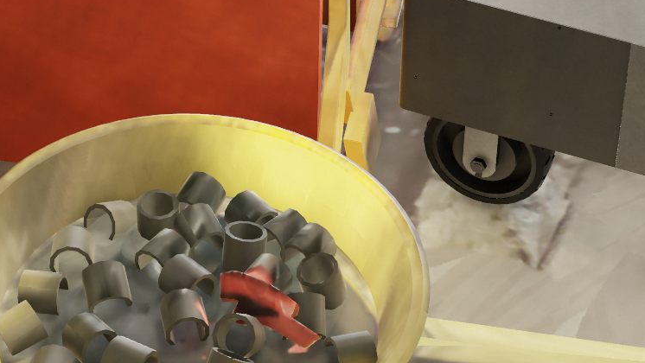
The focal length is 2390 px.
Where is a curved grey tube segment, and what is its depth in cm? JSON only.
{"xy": [173, 311], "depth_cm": 198.5}
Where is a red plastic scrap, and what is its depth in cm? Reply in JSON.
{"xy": [281, 314], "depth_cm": 199.2}
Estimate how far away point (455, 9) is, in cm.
280.9
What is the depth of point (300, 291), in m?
2.050
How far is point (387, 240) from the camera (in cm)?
205.3
